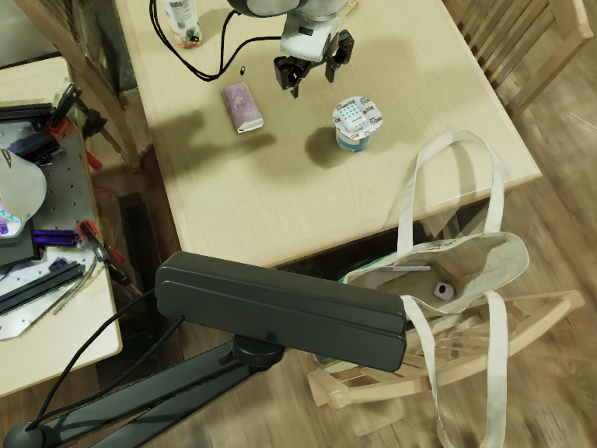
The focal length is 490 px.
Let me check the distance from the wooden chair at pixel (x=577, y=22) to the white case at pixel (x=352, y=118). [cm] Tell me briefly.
Close to 56 centimeters.
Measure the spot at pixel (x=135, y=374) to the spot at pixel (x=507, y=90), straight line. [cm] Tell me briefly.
That's roughly 180 centimeters.
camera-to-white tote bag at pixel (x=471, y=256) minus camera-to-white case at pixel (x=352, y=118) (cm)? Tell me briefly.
17 centimeters behind.
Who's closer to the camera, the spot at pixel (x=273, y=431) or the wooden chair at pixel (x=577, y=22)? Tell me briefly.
It's the wooden chair at pixel (x=577, y=22).
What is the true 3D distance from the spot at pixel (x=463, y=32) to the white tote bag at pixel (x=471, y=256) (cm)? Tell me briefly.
Close to 141 centimeters.
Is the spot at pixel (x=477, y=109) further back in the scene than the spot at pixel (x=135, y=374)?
no
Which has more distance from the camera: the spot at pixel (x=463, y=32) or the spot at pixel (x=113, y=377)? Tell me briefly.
The spot at pixel (x=463, y=32) is farther.
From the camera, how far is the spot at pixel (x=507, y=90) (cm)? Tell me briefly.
Looks like 204 centimeters.
